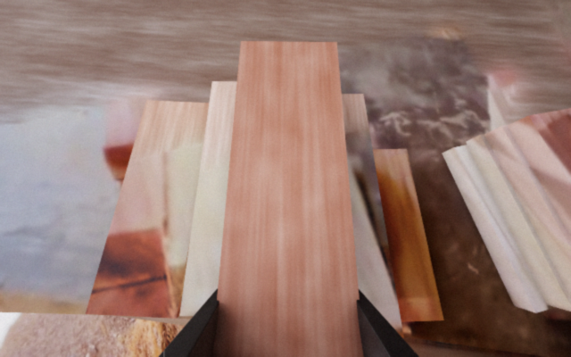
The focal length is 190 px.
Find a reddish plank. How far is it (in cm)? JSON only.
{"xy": [302, 178], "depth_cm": 11.1}
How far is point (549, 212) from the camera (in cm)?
19.0
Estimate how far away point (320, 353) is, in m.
0.088
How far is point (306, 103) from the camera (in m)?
0.124
